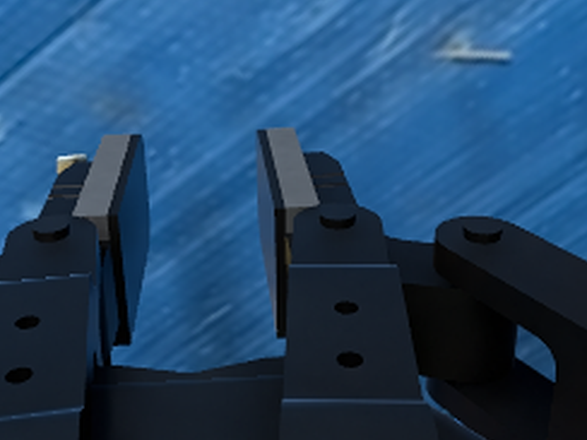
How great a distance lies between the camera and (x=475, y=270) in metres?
0.108

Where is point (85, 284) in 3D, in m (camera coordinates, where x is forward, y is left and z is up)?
(0.094, 0.022, -0.007)

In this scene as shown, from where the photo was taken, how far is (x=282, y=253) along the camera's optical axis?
0.128 meters

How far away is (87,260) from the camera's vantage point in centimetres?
10.9

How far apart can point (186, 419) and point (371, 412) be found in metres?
0.021

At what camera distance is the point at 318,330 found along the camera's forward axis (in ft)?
0.281

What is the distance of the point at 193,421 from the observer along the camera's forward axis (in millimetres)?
83

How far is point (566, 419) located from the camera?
101 mm

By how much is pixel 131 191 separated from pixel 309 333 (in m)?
0.062

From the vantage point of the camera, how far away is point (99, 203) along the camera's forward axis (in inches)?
5.00

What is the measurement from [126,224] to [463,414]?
0.056 metres

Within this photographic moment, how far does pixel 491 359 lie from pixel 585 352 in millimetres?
22

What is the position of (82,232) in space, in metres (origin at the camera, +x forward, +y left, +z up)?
(0.116, 0.028, -0.002)

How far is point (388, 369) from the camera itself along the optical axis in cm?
8.0

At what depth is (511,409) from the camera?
0.373ft

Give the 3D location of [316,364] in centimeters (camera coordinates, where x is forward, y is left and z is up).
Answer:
(8.1, -0.2, -1.3)
